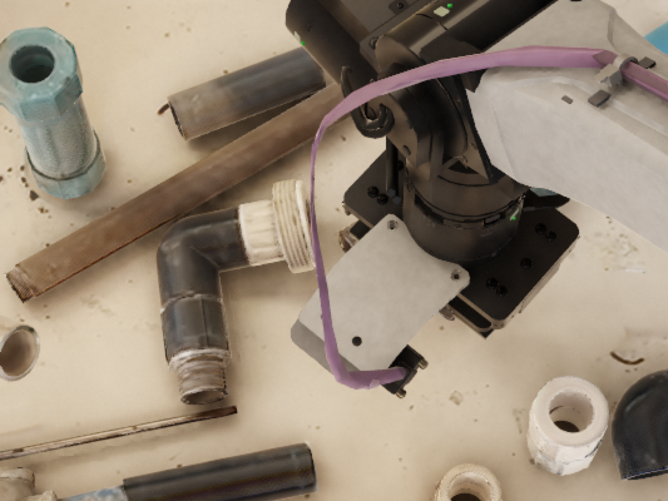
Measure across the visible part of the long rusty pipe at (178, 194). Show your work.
True span ≈ 2.1 cm
Opposite edges: (169, 178), (188, 211)
Apparent span = sqrt((188 - 169)^2 + (211 - 178)^2) = 38 px
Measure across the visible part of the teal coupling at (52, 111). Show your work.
True span ≈ 3.6 cm
Opposite edges: (16, 121), (83, 103)
Apparent span = sqrt((83 - 16)^2 + (121 - 103)^2) = 69 px
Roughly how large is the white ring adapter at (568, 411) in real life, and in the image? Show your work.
True span ≈ 4.4 cm
Opposite edges: (568, 375), (568, 460)
Apparent span = 460 - 375 = 85 px
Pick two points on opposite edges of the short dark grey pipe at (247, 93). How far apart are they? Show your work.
True span ≈ 2.7 cm
Opposite edges: (238, 69), (255, 114)
Apparent span = sqrt((255 - 238)^2 + (114 - 69)^2) = 48 px
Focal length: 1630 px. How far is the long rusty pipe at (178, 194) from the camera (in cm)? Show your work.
Distance from the camera = focal length * true span / apparent span = 1630 * 2.1 / 38 = 90.1 cm
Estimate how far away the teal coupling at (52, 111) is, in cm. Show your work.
Distance from the camera = focal length * true span / apparent span = 1630 * 3.6 / 69 = 85.0 cm
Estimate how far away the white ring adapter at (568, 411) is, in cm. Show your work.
Distance from the camera = focal length * true span / apparent span = 1630 * 4.4 / 85 = 84.4 cm
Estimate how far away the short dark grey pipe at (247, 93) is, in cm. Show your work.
Distance from the camera = focal length * true span / apparent span = 1630 * 2.7 / 48 = 91.7 cm
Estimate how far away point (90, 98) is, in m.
0.943
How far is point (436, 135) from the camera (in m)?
0.636
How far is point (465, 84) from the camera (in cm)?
60.3
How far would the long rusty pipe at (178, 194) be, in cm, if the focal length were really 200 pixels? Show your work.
Distance from the camera = focal length * true span / apparent span = 200 * 2.1 / 38 = 11.1 cm
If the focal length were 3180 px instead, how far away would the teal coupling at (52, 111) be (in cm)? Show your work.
Distance from the camera = focal length * true span / apparent span = 3180 * 3.6 / 69 = 165.9 cm
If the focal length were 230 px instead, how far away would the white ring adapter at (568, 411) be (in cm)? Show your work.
Distance from the camera = focal length * true span / apparent span = 230 * 4.4 / 85 = 11.9 cm
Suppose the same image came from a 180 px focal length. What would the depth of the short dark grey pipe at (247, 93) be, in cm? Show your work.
Distance from the camera = focal length * true span / apparent span = 180 * 2.7 / 48 = 10.1 cm
